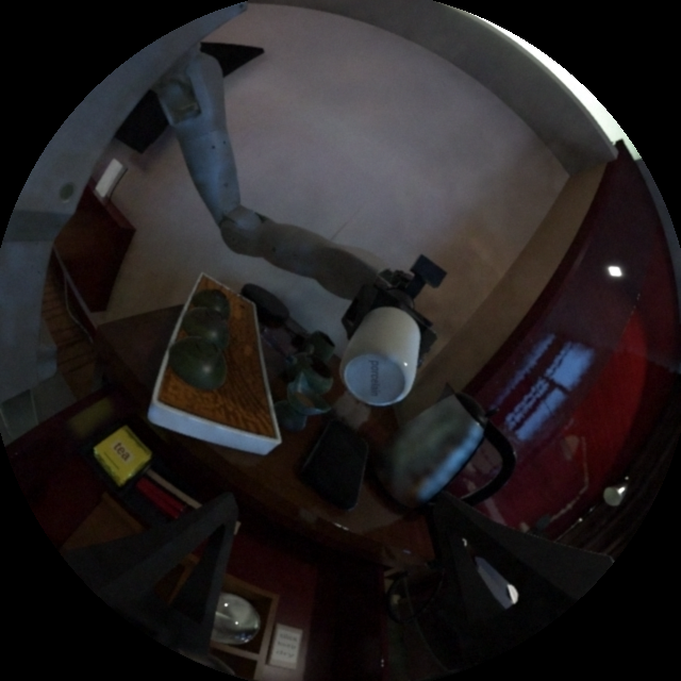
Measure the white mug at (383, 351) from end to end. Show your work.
Actual size ≈ 11.0 cm
Edges: (366, 403), (398, 308)
Size in pixels = √((398 − 366)² + (403 − 308)²) = 100 px
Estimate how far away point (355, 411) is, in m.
0.561
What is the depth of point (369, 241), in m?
0.722
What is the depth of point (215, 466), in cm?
22.2
